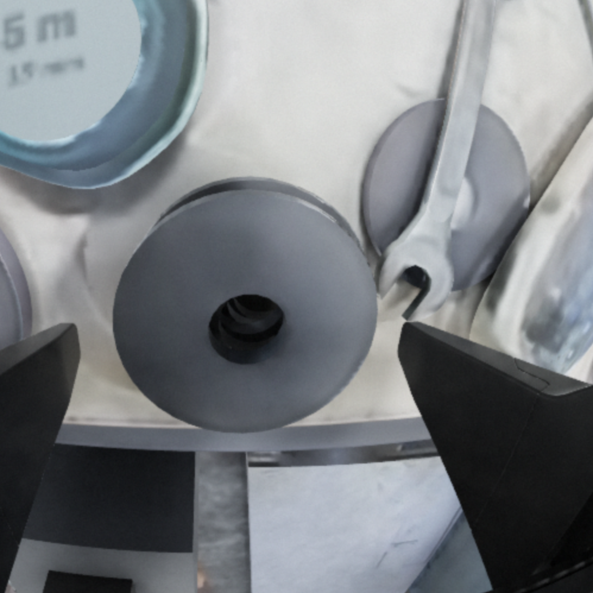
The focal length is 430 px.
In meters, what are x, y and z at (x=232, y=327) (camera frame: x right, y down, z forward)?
(-0.020, 0.010, 0.135)

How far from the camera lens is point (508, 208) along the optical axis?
0.154 metres

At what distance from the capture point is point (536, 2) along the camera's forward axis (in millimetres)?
130

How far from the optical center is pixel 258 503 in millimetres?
1216

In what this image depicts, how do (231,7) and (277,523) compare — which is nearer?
(231,7)

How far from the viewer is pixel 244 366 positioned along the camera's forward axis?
0.120 m

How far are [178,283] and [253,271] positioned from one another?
0.77 inches

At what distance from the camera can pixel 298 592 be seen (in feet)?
5.021

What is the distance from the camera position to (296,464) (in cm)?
117.9

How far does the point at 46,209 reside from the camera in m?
0.127

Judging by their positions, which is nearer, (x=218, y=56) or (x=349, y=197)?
(x=218, y=56)

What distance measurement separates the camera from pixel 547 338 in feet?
0.471

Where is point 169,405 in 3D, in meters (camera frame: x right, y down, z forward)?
(-0.037, 0.033, 0.121)

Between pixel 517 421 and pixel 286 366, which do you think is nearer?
pixel 517 421

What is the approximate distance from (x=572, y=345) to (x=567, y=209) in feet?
0.172

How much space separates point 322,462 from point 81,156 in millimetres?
1230

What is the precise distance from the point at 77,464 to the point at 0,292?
0.194 meters

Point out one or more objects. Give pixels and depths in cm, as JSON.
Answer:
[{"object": "grey metal ring", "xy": [295, 378], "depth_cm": 12.5}, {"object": "teal tape measure", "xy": [56, 95], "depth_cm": 8.0}, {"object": "small silver wrench", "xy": [442, 194], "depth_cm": 13.6}]
